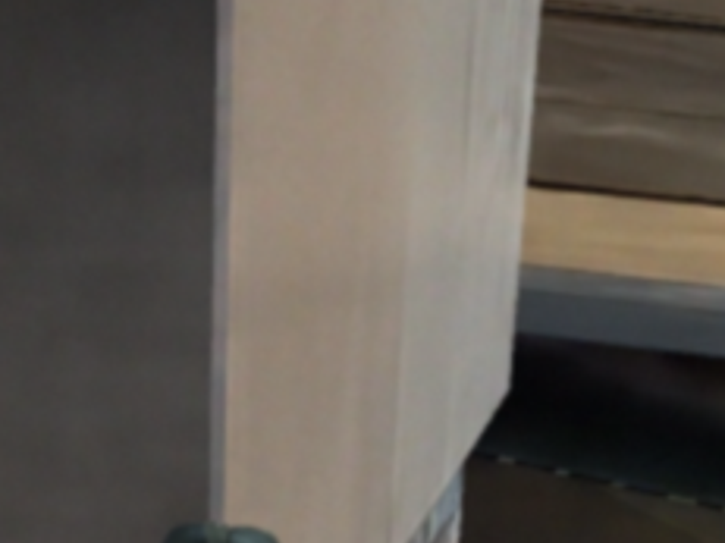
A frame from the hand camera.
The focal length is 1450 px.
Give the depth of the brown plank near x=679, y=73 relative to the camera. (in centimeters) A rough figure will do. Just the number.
61
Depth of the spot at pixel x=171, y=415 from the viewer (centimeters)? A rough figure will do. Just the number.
14
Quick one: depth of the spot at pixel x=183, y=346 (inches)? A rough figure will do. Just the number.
6
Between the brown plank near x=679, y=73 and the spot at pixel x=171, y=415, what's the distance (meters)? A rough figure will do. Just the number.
0.50
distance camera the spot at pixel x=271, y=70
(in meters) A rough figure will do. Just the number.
0.14
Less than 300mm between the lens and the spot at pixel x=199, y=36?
yes
